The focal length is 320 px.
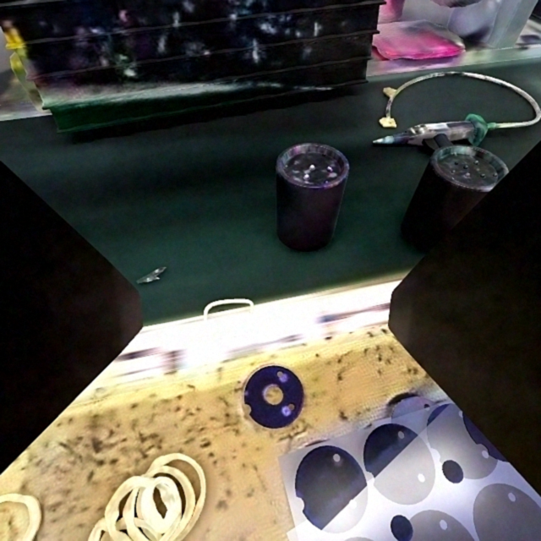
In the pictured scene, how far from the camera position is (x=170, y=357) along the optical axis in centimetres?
27.3

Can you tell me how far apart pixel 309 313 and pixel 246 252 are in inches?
4.62

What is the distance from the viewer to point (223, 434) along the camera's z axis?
9.35 inches

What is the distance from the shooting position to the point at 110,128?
0.528m

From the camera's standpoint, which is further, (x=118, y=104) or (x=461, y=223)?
(x=118, y=104)

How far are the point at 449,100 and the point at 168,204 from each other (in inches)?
21.27

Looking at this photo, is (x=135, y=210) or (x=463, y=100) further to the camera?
(x=463, y=100)

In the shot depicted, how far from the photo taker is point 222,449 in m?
0.232

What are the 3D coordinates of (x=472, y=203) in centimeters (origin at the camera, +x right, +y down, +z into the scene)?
(19.4, -6.4, 30.2)

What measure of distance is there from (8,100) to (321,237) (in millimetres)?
590

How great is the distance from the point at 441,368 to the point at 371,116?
579 millimetres

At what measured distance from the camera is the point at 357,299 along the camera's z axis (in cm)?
30.6

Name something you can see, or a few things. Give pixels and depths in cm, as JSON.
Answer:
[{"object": "translucent sheet", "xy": [363, 451], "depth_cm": 22.1}, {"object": "cylinder", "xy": [316, 195], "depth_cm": 29.9}, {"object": "dark disc", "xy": [283, 418], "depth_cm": 24.2}, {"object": "pink packet", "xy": [445, 41], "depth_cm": 63.0}, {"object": "grey glue gun", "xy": [455, 129], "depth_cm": 47.9}]

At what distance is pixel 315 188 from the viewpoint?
29.2 centimetres

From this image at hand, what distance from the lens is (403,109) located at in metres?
0.561

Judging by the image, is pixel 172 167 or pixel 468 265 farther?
pixel 172 167

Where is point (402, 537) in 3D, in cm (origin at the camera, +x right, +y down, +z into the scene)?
(8.1, 16.2, 19.2)

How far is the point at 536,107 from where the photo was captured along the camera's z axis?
551 millimetres
